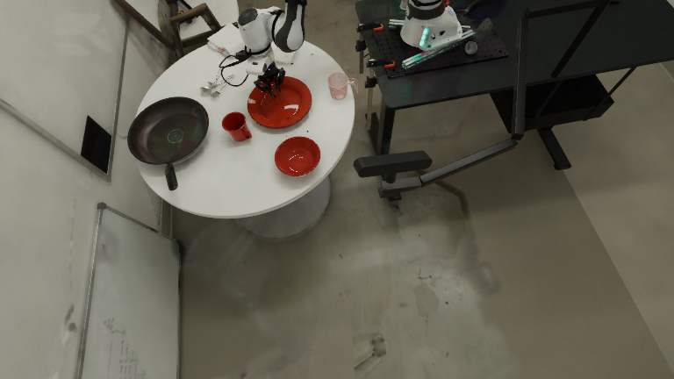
Give the depth of the spot at pixel <180, 63> relative to the camera. Measure in m. -> about 1.57 meters
Give the depth of the red bowl located at <306, 160> relative to the camera. Measure in m. -> about 1.30 meters
Give the depth of the black frying pan located at <167, 137> relative to the camera. Measure in m. -> about 1.39 meters
Give the depth of the spot at pixel <32, 343> relative to the camera. Measure in m. -> about 1.04 meters
